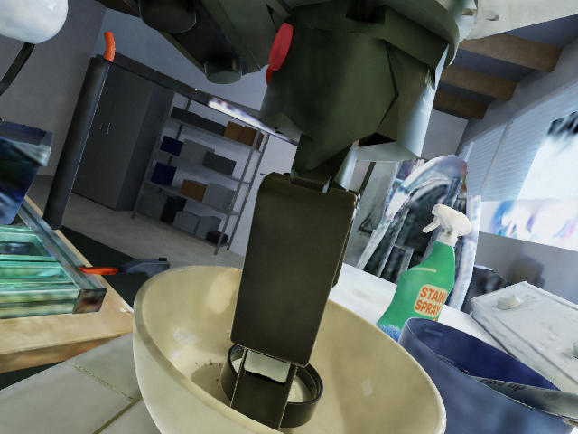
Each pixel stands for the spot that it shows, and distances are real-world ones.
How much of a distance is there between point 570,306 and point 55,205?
1.190 metres

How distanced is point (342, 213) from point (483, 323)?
3.560 feet

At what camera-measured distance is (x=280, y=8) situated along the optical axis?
13.1cm

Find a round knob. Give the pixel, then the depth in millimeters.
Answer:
(512,298), 918 millimeters

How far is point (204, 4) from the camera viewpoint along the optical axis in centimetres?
14.0

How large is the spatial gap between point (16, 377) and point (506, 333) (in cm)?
178.3

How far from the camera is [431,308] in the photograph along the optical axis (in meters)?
0.627

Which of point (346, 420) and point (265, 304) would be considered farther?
point (346, 420)

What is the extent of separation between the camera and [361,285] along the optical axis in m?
0.954

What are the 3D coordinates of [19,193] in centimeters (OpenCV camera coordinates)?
(-47.6, -4.2, 59.0)

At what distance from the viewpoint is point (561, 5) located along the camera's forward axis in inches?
4.42

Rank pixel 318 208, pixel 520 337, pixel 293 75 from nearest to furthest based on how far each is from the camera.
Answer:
pixel 318 208 → pixel 293 75 → pixel 520 337

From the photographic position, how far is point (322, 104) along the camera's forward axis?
4.72 inches

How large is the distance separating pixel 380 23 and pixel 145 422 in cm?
17.8

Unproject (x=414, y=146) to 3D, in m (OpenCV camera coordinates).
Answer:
(0.053, -0.030, 0.142)

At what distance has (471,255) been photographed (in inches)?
51.59

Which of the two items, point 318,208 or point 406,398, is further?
point 406,398

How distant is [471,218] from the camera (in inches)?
51.53
